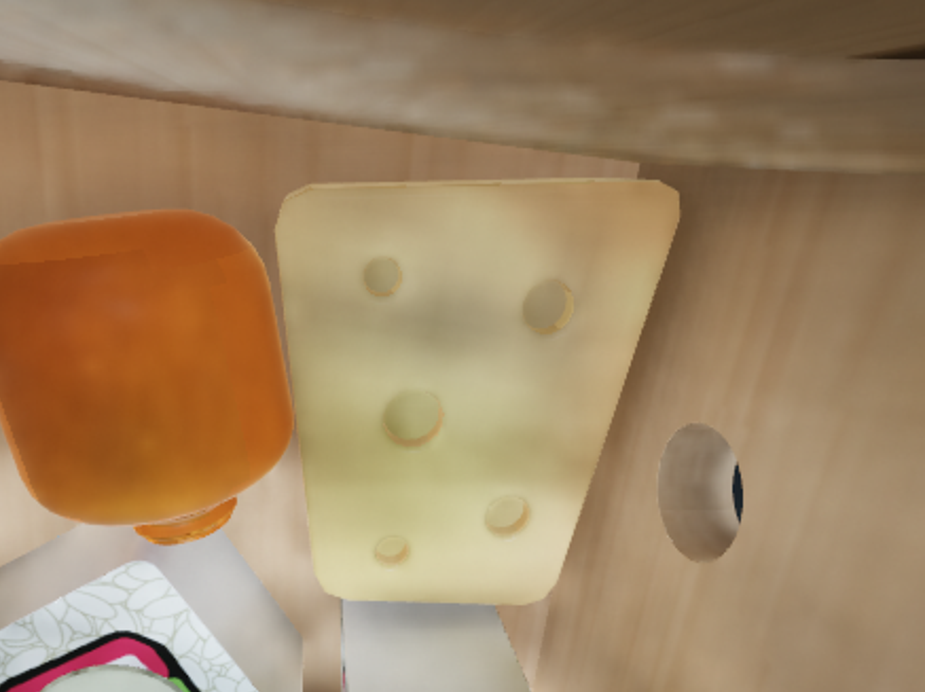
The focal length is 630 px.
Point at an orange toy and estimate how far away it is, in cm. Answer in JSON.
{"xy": [157, 392], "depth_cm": 5.8}
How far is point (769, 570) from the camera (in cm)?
6.0
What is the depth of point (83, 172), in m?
0.076
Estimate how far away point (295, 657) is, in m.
0.098
